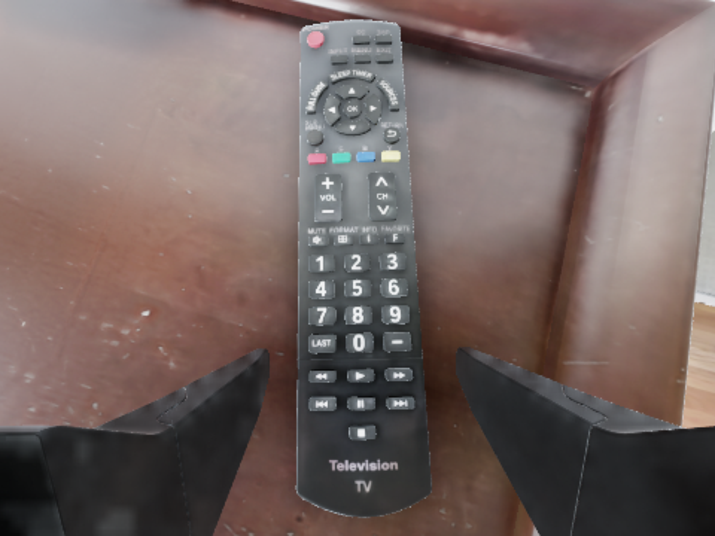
Question: Tell me how far the end effector's fingertips are from the spot at (70, 42). Measure in millimetres.
Answer: roughly 248 mm

Question: Which horizontal and vertical shift centers the end effector on the spot at (75, 297) in millimetres?
Answer: left 141 mm, up 13 mm

Question: Where do I need to move, side to side and up and down, to be pointing at the spot at (587, 66) in millimetres?
Answer: right 120 mm, up 129 mm

Question: Would the spot at (75, 297) remain out ahead of the end effector after it moves 80 mm forward?
Answer: no

Question: how far till the fingertips are even with the spot at (587, 66)
Measure in millimetres.
Answer: roughly 72 mm

